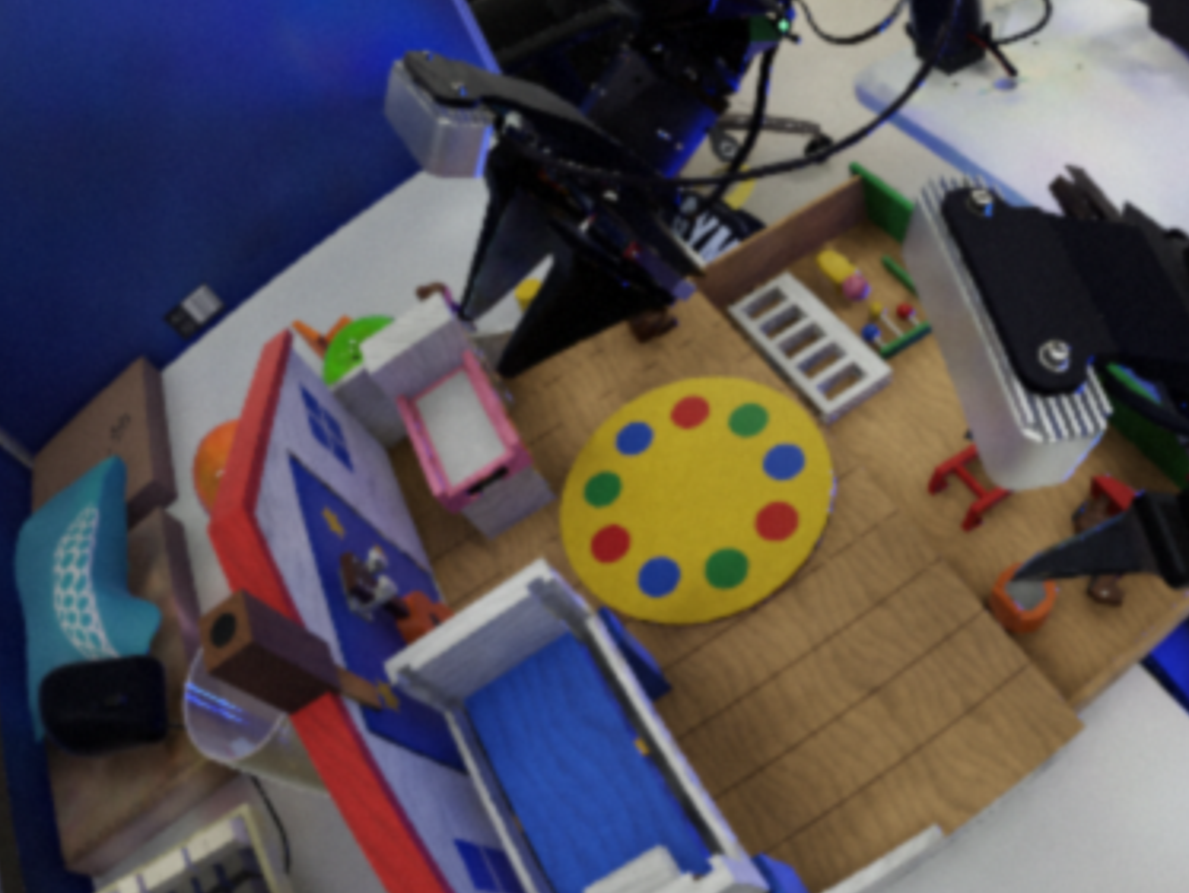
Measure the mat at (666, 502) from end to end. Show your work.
Actual size ≈ 13.0 cm
Endpoints: (562, 502), (832, 502)
Size in the image = 832 - 562 = 270 px
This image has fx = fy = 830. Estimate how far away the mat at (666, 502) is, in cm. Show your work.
Depth = focal length * actual size / size in the image = 830 * 13.0 / 270 = 40.0 cm
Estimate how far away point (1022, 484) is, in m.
0.17
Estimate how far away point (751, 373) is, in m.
0.42
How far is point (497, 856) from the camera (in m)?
0.25
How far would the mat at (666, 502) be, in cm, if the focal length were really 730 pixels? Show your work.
Depth = focal length * actual size / size in the image = 730 * 13.0 / 270 = 35.1 cm
